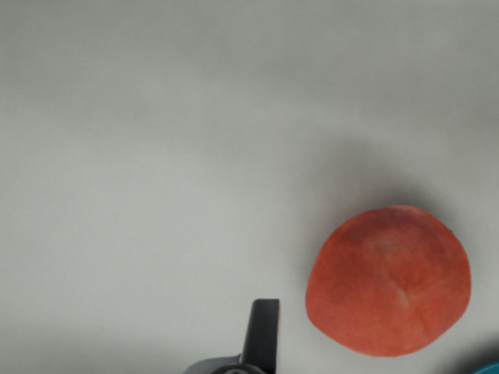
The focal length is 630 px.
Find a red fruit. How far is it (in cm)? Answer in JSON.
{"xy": [398, 259], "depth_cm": 17.0}
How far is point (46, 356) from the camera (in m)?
0.229
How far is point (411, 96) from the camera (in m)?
0.216
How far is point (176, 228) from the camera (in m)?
0.221
